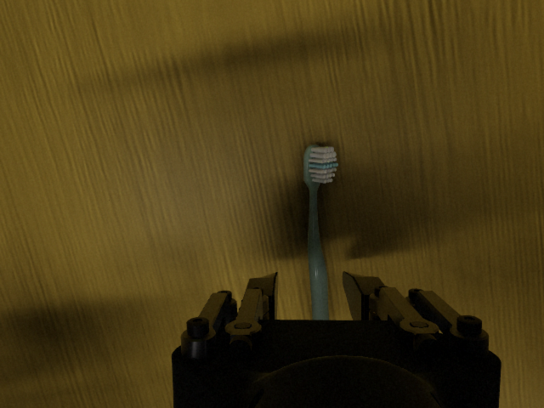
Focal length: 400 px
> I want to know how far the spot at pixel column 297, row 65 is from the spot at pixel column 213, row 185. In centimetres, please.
8.8 cm
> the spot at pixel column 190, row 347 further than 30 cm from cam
no
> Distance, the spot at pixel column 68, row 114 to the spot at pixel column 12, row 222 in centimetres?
8.2 cm
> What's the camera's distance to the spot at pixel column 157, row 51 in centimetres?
23.6 cm
